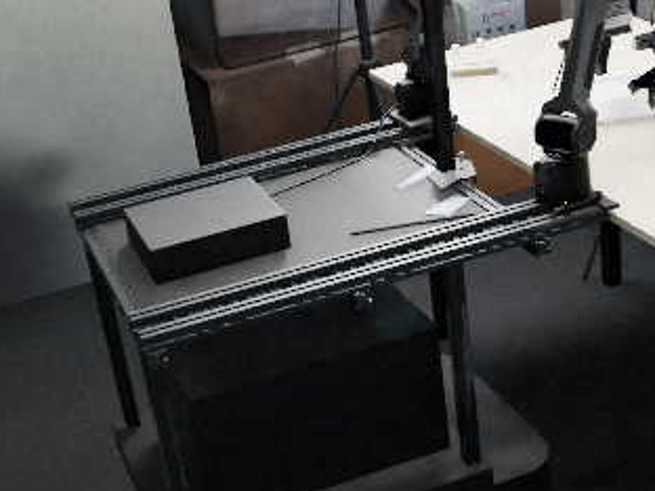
Operator: does the dark box at (x=196, y=233) sit further than 1 meter away from the lens
Yes or no?
Robot: Yes.
Operator: does the surface at (x=395, y=267) sit further than 3.8 meters away from the lens
Yes or no?
Robot: No.
Operator: does the surface at (x=416, y=171) sit further than 6 meters away from the lens
Yes or no?
Robot: No.
Operator: does the surface at (x=38, y=399) sit further than 7 meters away from the lens
Yes or no?
Robot: No.
